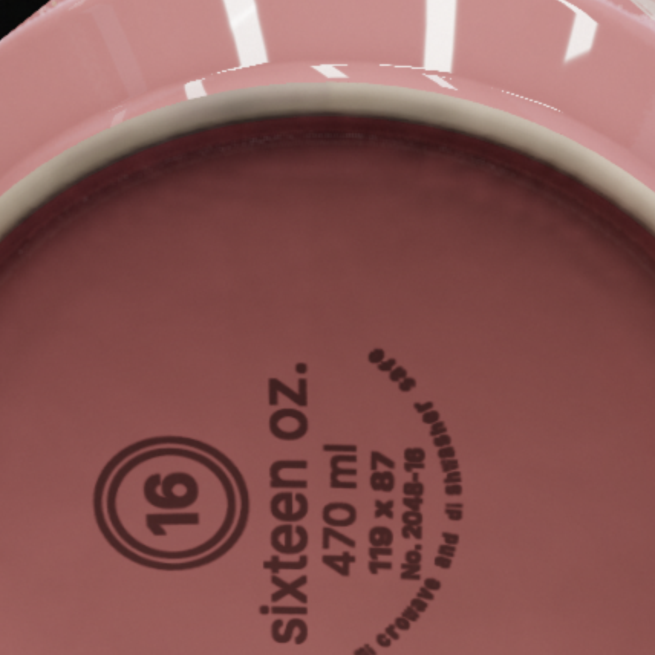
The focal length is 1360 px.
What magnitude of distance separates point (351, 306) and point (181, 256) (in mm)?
13

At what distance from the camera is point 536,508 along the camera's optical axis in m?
0.10

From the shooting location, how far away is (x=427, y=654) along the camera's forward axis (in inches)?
4.39

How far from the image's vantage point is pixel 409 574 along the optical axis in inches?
4.30

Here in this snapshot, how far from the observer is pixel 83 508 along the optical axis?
10.7 cm

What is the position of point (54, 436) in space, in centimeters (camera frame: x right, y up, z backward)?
(-2.1, -0.8, -10.4)

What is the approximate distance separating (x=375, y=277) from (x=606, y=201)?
1.8 cm

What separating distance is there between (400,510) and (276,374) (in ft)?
0.05

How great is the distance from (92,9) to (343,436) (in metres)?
0.04

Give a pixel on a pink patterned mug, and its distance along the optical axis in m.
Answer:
[380, 161], 0.093 m

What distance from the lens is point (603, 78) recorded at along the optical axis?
3.56 inches

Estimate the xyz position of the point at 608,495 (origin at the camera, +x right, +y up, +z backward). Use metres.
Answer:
(0.021, -0.013, -0.104)

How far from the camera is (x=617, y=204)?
0.294ft

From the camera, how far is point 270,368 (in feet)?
0.34

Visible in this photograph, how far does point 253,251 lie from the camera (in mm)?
97
